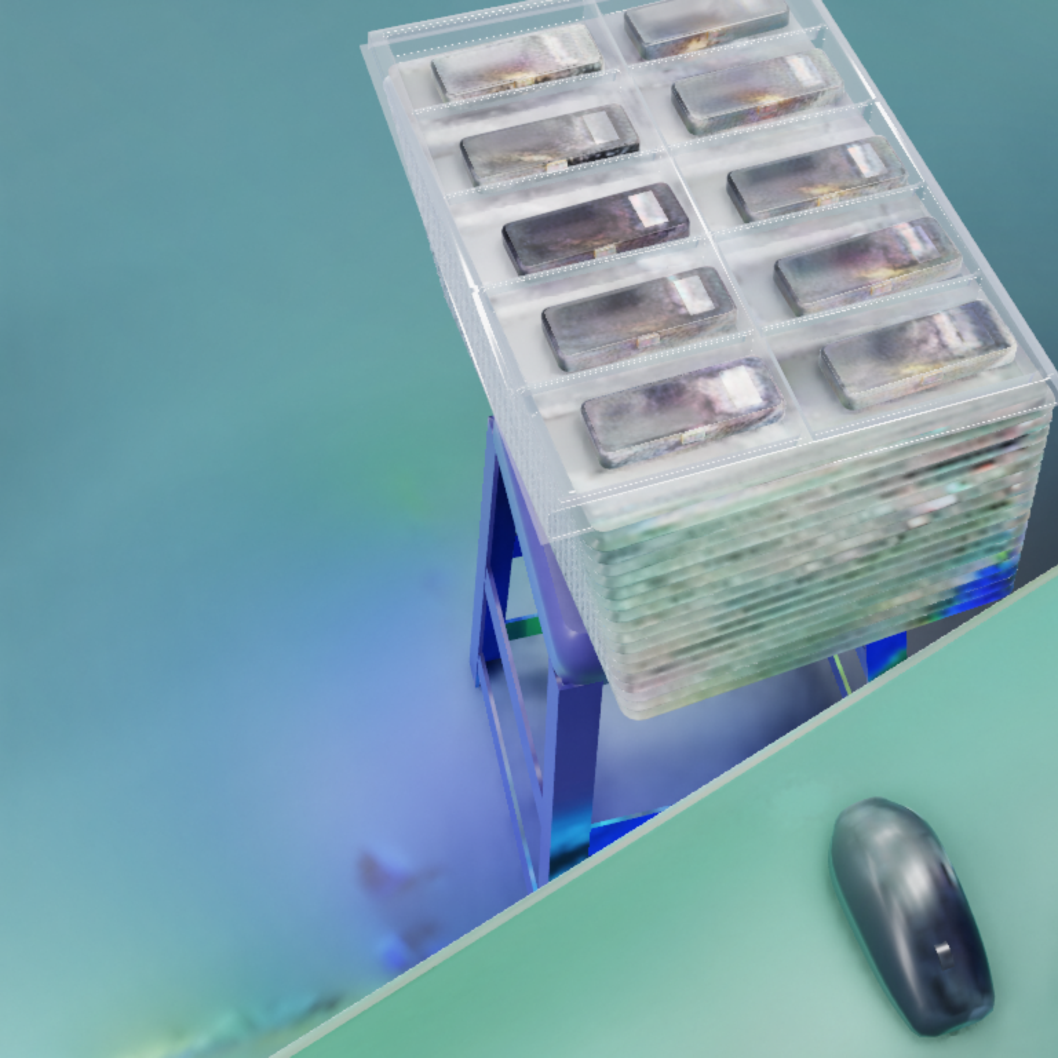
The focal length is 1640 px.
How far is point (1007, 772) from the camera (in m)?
0.821
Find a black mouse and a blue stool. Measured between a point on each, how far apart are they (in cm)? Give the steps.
Black mouse: pixel (894, 930), depth ≈ 74.0 cm
Blue stool: pixel (576, 779), depth ≈ 127.4 cm
Offset in the image plane ≈ 18.6 cm
Depth offset = 127.4 - 74.0 = 53.4 cm
Distance = √(offset in the image plane² + depth offset²) = √(18.6² + 53.4²) = 56.5 cm
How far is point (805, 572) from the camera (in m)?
1.035
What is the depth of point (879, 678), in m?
0.852
